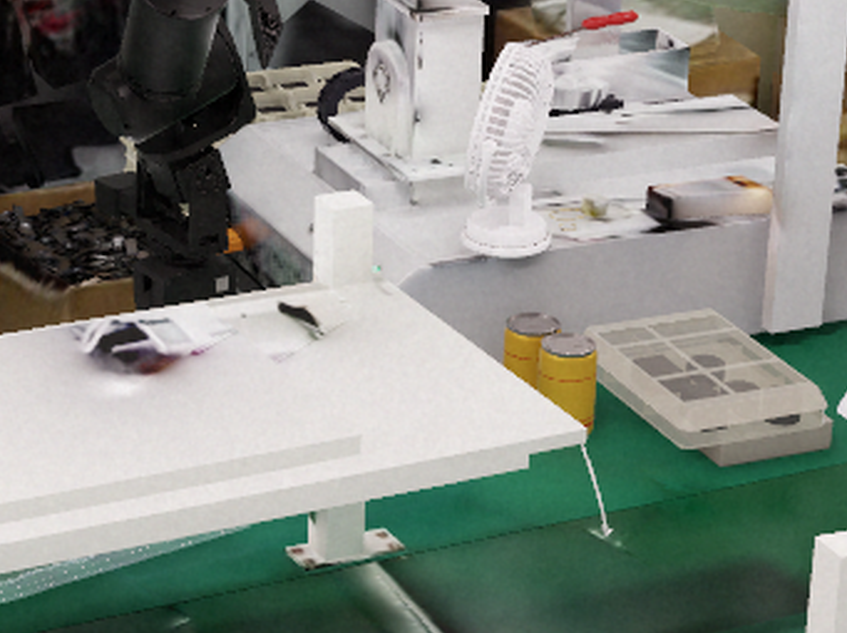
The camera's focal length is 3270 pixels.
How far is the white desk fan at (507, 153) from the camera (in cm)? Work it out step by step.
Real size: about 21.2 cm
Edge pixels: (506, 257), (509, 42)
Apparent size = sqrt((509 - 506)^2 + (257 - 42)^2) = 215 px
Depth = focal length * real size / apparent size = 3270 * 21.2 / 215 = 322.4 cm
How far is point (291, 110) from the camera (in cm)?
377.1
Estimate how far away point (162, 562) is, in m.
2.944
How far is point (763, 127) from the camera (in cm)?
352.9
